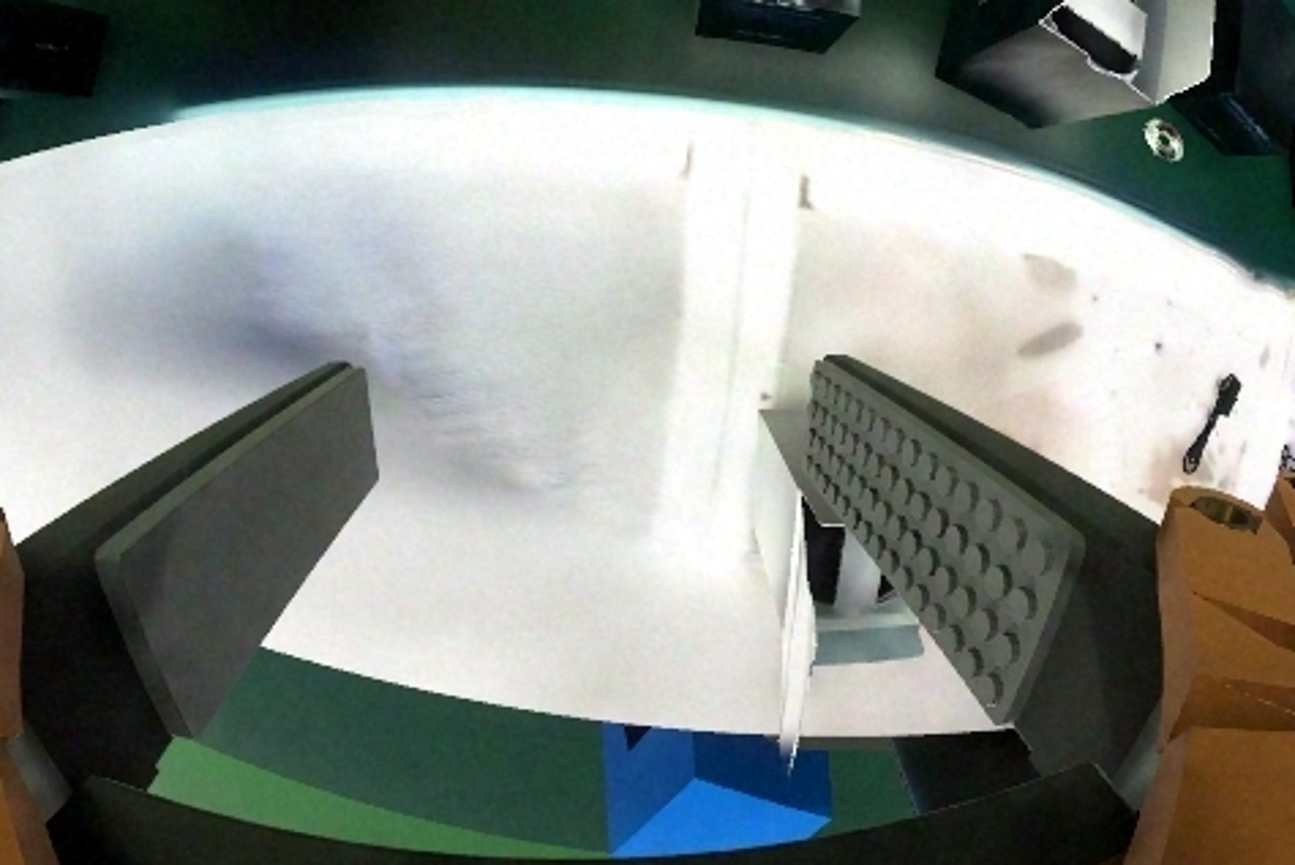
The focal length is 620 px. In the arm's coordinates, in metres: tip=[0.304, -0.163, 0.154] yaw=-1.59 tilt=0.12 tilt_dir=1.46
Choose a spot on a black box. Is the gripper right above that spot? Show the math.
Black box: at (991, 53)
Where the gripper would land: (637, 286)
Offset right in the picture ~ 0.174 m
Offset up in the picture ~ 0.130 m
Picture right, in the arm's axes = (cos(yaw), sin(yaw)) = (cos(-1.59), sin(-1.59)) = (-0.019, -1.000)
Picture up, in the arm's axes = (-sin(yaw), cos(yaw)) = (1.000, -0.019)
Move = offset right * picture right + offset up * picture up = 0.174 * (-0.019, -1.000) + 0.130 * (1.000, -0.019) = (0.127, -0.176) m
Goal = tip + move = (0.304, -0.163) + (0.127, -0.176) = (0.431, -0.339) m
Length of the move = sqrt(0.127**2 + (-0.176)**2) = 0.217 m
Lined up (within 0.02 m)? 0.217 >= 0.02, so no
